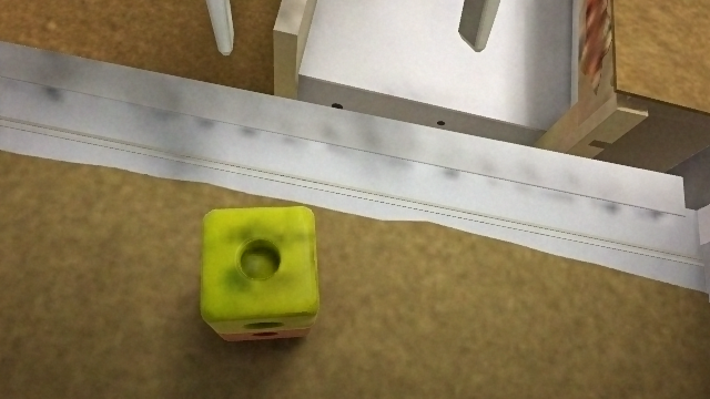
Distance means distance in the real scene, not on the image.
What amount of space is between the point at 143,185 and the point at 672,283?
24.3cm

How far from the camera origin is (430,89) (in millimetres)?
415

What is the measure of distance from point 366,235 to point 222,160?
74mm

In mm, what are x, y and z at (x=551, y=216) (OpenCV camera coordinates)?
(93, 8, 244)

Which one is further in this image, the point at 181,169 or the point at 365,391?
the point at 181,169

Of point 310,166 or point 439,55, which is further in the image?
point 439,55

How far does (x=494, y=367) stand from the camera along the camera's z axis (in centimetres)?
21.4

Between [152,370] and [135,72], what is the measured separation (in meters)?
0.138

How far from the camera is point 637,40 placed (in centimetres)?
30.4

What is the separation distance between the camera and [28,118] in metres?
0.233

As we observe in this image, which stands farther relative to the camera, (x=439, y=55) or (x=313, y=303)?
(x=439, y=55)

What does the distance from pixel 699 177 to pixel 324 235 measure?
193 millimetres

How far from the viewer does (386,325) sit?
21.5 centimetres

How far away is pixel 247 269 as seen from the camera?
157mm

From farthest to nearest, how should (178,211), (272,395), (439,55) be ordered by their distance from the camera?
(439,55), (178,211), (272,395)

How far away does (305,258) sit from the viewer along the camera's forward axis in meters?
0.151

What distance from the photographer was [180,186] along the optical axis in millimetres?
227

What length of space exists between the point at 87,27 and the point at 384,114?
0.334m

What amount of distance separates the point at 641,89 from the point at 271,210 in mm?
239

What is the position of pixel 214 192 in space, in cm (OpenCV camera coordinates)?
(-6.2, -0.3, 22.8)

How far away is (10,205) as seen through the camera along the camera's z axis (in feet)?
0.707

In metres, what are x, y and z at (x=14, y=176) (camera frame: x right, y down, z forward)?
(-0.145, -0.010, 0.220)

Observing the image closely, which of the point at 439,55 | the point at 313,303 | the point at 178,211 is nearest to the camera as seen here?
the point at 313,303
